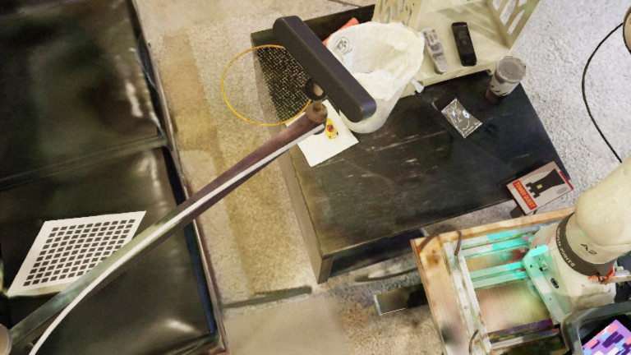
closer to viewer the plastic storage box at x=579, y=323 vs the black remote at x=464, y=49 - The plastic storage box
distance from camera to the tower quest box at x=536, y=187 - 5.5 feet
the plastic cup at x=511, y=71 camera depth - 5.5 feet
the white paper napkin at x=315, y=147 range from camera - 5.6 feet
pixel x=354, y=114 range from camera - 2.2 feet
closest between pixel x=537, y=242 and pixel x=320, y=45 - Pixel x=320, y=45
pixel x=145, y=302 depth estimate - 5.1 feet
